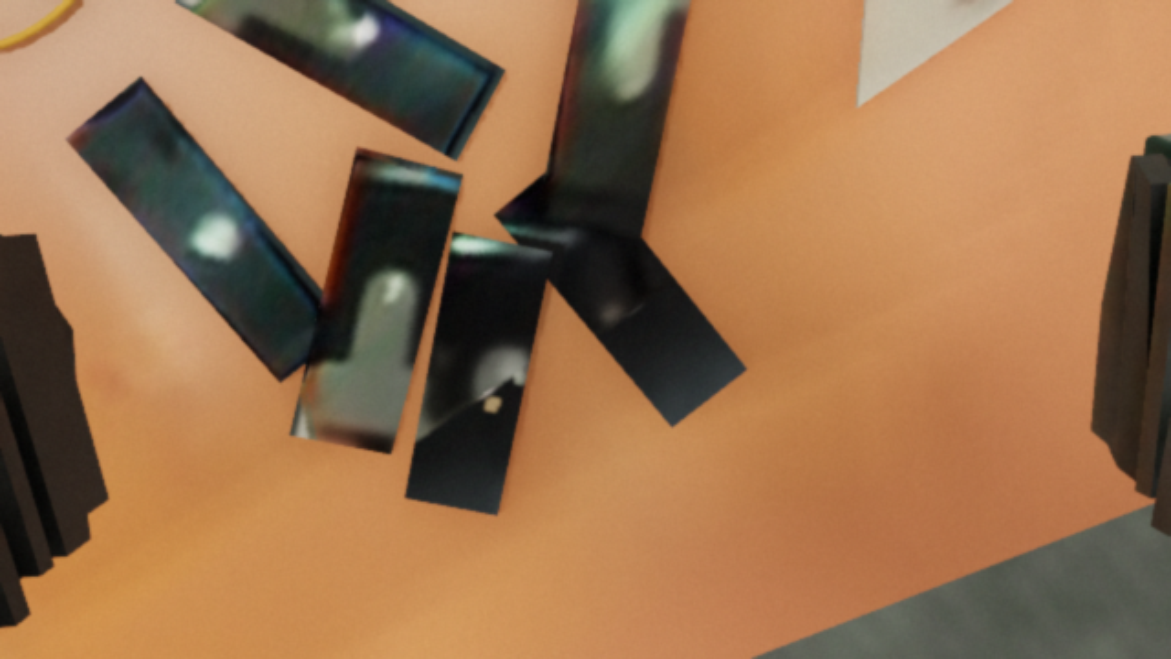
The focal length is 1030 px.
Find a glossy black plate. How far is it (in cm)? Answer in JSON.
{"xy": [350, 335], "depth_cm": 21.8}
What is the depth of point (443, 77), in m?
0.208
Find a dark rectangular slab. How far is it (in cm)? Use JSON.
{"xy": [423, 63], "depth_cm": 20.7}
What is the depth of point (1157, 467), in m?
0.072
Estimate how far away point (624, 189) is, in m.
0.213
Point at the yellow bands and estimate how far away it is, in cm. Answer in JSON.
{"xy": [63, 6], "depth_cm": 20.1}
